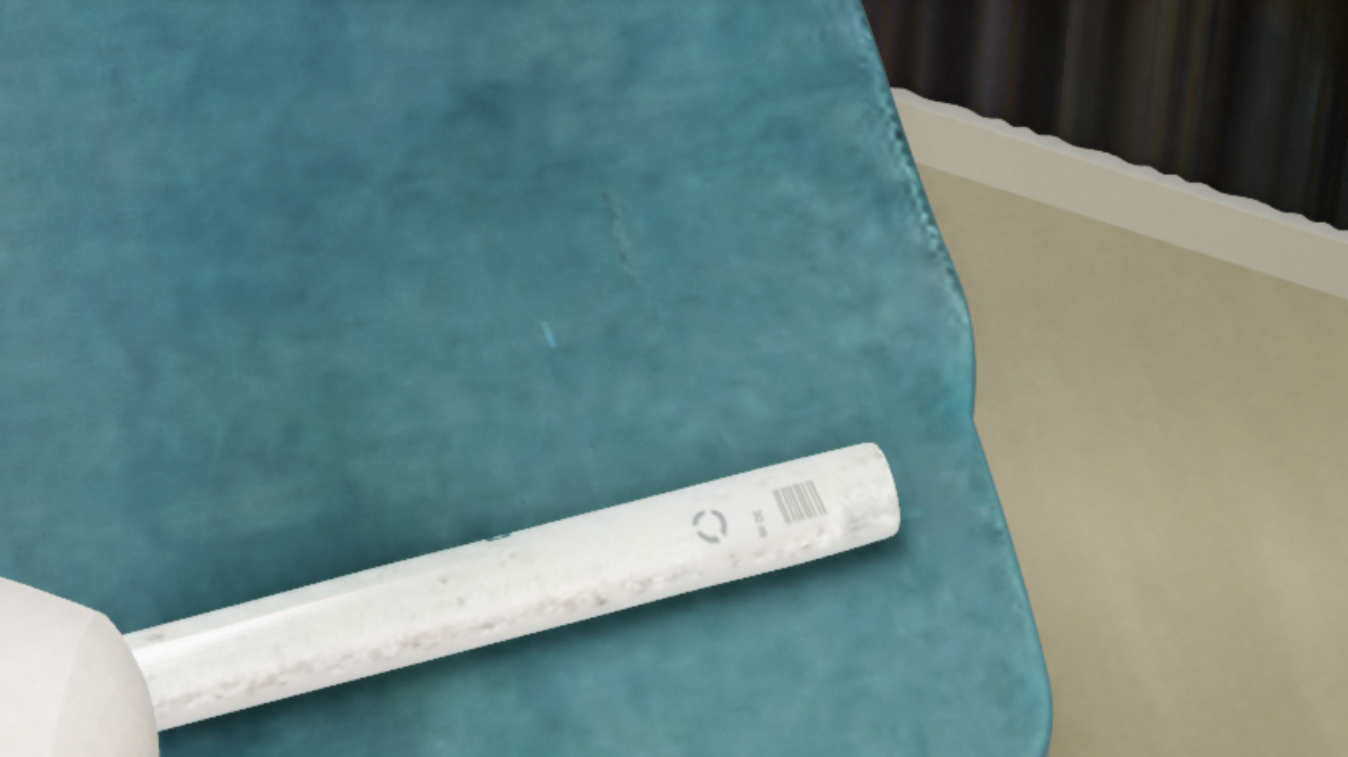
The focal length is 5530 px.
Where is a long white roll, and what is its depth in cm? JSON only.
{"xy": [180, 687], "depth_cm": 200.2}
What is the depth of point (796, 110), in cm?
220.1
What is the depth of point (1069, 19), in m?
2.669
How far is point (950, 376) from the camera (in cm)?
212.4
